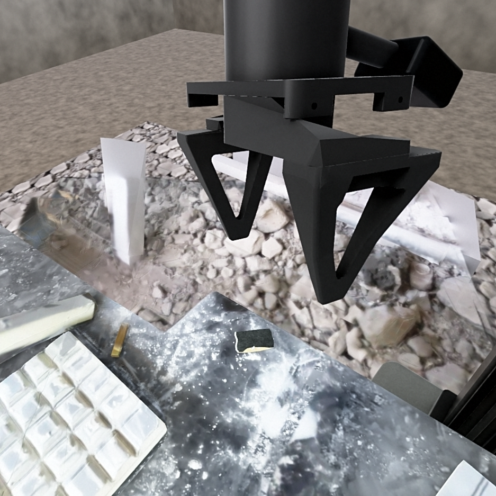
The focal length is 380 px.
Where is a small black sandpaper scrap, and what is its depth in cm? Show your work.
Pixel: (244, 343)
Edges: (236, 343), (273, 338)
Apparent span = √((273 - 236)² + (343 - 338)²) = 37 px
Actual span ≈ 4.2 cm
Distance = focal length × actual span / apparent span = 380 × 4.2 / 37 = 43.1 cm
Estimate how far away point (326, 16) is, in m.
0.15
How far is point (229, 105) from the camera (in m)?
0.17
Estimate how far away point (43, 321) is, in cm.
44.3
